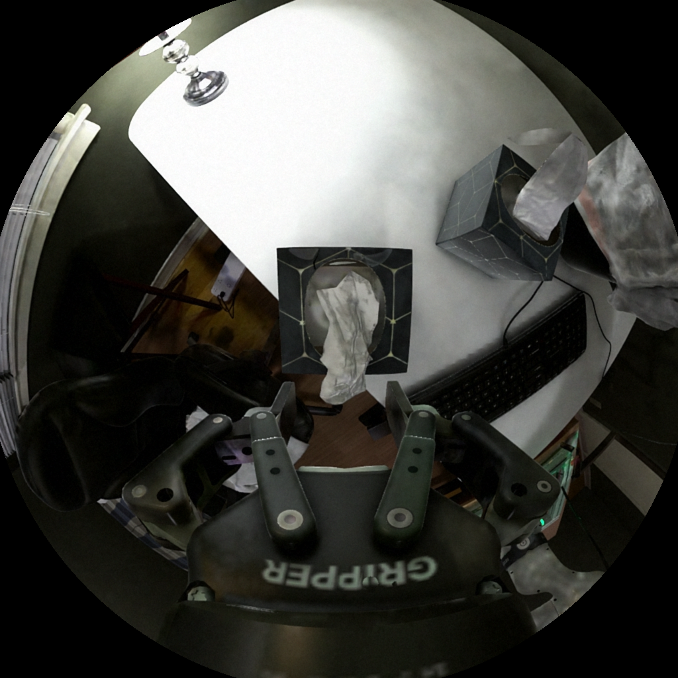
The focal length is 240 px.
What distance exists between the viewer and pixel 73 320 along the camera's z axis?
1.412 ft

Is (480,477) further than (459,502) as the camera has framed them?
No

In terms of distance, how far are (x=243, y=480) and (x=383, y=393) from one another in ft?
2.395

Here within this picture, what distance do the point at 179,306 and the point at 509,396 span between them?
1366 millimetres

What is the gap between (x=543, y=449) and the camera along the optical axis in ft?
1.380

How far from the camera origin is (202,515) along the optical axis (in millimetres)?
582

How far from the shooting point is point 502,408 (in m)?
0.351

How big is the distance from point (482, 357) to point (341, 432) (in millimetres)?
1036

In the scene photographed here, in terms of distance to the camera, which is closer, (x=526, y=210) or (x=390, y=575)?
(x=390, y=575)

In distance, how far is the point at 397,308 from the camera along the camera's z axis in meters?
0.197

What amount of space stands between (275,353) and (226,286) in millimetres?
389

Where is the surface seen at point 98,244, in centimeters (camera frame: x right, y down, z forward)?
(-77.0, -30.2, 46.5)

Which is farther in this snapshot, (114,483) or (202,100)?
(114,483)

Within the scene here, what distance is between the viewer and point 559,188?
12.5 centimetres

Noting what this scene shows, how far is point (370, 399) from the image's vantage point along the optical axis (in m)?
1.184

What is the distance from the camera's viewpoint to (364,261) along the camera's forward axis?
0.617ft

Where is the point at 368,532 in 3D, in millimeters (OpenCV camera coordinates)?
(7, 48, 47)
